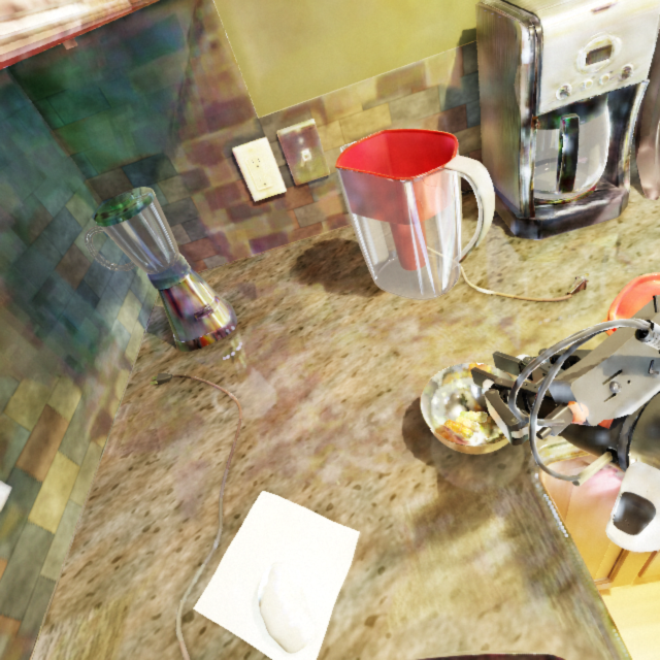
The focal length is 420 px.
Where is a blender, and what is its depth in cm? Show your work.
Location: (209, 316)
Endpoints: (177, 261), (211, 343)
Span in the image = √((211 - 177)² + (343 - 261)²) = 89 px
True span ≈ 17.0 cm
Distance from the camera = focal length · true span / span in the image = 420 · 17.0 / 89 = 80.2 cm
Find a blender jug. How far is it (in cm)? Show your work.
Location: (138, 221)
Endpoints: (90, 255), (166, 221)
Span in the image = √((166 - 90)² + (255 - 221)²) = 83 px
True span ≈ 14.4 cm
Distance from the camera = focal length · true span / span in the image = 420 · 14.4 / 83 = 72.9 cm
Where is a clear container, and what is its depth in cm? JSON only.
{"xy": [391, 212], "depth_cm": 61.9}
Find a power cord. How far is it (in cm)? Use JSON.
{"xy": [576, 286], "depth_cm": 64.4}
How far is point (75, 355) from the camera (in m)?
0.703
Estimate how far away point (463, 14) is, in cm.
74.9
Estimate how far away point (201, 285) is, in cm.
80.3
